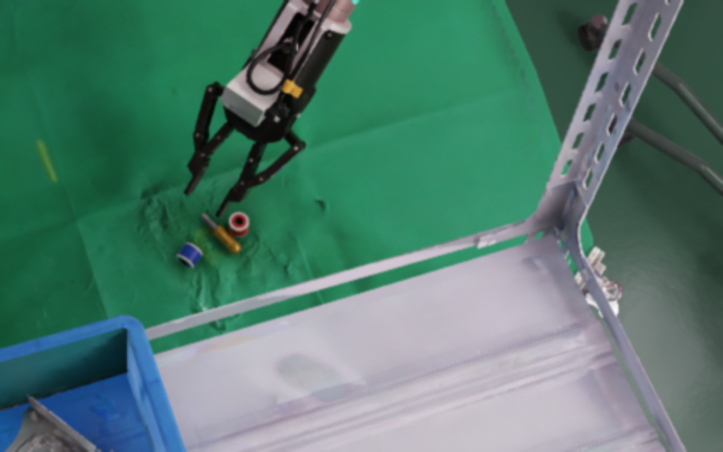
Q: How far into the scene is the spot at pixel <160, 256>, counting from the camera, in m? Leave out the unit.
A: 1.8
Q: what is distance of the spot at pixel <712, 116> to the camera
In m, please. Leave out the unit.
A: 2.8
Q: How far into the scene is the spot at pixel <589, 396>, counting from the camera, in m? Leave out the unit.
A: 1.5
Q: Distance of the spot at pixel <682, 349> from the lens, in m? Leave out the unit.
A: 2.8
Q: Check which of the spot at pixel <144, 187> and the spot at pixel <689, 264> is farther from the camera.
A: spot at pixel <689, 264>
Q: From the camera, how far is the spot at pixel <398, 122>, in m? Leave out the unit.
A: 1.9
